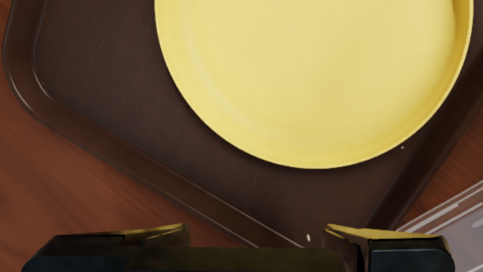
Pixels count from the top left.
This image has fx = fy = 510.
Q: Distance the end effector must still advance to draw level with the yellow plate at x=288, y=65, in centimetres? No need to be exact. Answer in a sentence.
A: Along the gripper's pointing direction, the yellow plate lies ahead of the fingertips by 14 cm.
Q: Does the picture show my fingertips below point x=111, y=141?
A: Yes.
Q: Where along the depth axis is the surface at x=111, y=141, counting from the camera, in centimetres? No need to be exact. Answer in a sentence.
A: Along the camera's viewing axis, the surface at x=111, y=141 is 38 cm out.
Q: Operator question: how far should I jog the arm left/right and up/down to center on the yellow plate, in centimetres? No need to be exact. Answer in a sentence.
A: The horizontal and vertical correction to target the yellow plate is 2 cm to the right and 5 cm up.
